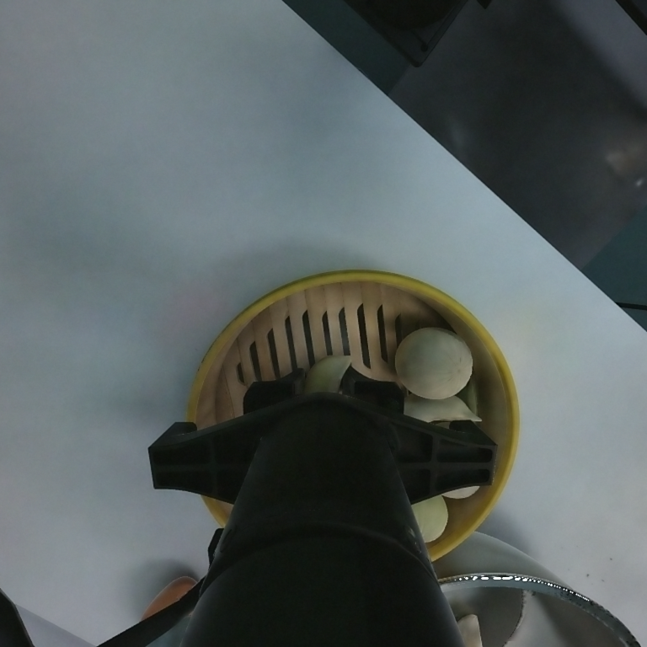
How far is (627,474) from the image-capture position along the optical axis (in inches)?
9.35

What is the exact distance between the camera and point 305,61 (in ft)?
0.596

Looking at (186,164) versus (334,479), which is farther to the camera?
(186,164)

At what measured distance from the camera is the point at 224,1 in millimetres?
175

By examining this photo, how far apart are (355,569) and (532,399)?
26.1cm

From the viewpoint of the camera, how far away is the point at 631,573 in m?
0.256

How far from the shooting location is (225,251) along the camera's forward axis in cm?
20.2

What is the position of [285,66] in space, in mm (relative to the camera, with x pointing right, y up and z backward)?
(-28, 190, -182)

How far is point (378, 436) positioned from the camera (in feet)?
0.300

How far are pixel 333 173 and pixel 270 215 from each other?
5.9 centimetres

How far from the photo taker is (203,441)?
10.6 cm

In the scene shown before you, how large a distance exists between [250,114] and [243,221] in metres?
0.078

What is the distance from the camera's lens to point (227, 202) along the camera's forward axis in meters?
0.197

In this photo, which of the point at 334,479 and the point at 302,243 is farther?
the point at 302,243

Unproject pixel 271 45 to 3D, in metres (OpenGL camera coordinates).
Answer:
(-0.038, 0.203, -0.180)

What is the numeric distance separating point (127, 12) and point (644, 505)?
2.010ft

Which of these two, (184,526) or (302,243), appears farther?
(184,526)

